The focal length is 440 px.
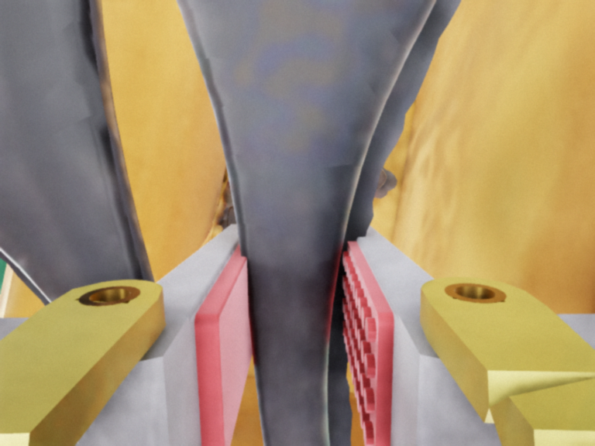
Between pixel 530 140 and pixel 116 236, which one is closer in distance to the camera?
pixel 116 236

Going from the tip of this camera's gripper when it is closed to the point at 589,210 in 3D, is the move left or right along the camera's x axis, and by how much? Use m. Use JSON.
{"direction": "right", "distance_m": 0.179}

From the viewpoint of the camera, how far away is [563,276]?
0.925 feet

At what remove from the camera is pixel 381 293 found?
6.3 centimetres

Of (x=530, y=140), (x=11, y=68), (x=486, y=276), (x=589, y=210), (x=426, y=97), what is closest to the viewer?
(x=11, y=68)

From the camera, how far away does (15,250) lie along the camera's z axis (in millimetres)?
87

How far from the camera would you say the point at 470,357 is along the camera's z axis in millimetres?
34

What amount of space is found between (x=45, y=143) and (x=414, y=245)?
58.5 cm

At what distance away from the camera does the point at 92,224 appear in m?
0.08

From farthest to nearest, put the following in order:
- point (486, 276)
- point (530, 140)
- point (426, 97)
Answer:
point (426, 97), point (486, 276), point (530, 140)

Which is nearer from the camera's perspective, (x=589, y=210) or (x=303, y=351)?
(x=303, y=351)

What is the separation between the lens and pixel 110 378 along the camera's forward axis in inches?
1.37

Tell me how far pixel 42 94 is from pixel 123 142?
294mm

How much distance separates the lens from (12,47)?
7.8 centimetres

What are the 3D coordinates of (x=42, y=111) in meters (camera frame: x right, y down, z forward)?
(-0.045, -0.020, 0.079)

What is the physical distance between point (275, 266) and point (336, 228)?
0.55 inches

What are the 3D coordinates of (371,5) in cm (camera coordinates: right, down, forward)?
(1.3, -3.9, 7.9)

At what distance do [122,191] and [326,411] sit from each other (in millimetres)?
59

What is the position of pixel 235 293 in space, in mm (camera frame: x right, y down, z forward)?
(-10, 11, 69)

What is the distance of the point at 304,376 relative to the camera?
0.09 metres

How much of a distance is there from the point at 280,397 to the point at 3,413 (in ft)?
0.21

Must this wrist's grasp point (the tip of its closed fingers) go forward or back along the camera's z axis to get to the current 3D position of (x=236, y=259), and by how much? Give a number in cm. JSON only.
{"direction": "back", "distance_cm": 2.8}

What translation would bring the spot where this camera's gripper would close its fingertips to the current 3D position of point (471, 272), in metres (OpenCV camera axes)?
(0.173, 0.037, 0.335)

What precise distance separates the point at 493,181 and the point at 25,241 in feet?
1.43

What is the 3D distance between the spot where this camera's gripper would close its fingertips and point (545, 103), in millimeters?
344

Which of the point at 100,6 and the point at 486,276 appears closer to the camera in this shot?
the point at 100,6

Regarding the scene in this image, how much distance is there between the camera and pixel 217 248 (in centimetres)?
8.6
